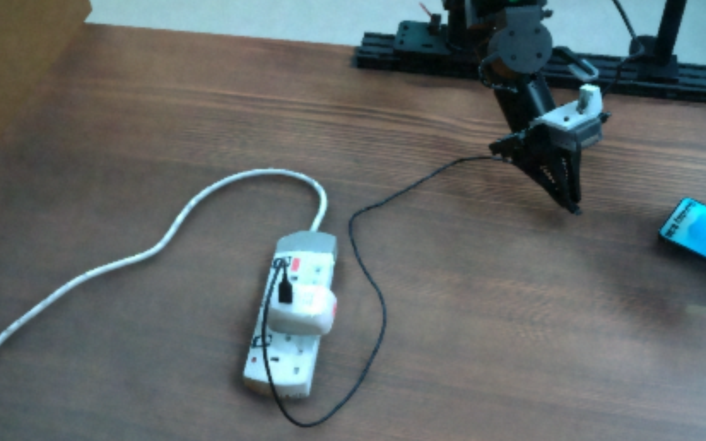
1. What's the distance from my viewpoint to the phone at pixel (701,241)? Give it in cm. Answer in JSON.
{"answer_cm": 107.5}
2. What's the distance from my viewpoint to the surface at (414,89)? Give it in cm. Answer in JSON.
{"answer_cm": 131.0}
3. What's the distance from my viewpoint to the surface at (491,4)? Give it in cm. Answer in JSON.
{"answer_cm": 107.8}
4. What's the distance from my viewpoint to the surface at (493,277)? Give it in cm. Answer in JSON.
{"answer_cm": 106.8}
